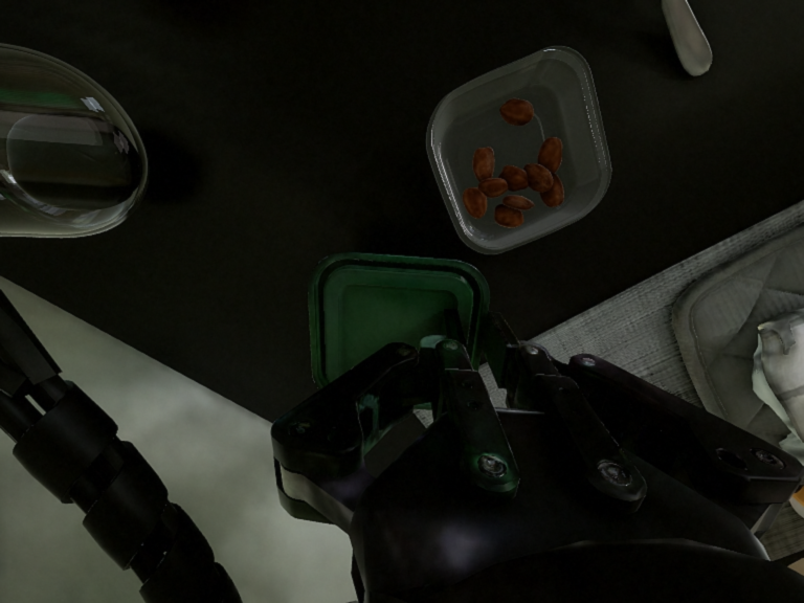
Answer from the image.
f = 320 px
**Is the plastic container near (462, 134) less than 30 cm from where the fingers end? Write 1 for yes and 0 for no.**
1

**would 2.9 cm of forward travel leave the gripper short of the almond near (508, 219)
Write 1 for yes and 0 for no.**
1

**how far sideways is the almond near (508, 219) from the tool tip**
2.9 cm to the right, more or less.

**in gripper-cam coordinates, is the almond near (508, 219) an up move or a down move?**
Move up in the image.

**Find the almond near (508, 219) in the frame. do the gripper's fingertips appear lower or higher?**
The gripper's fingertips are lower in the frame.

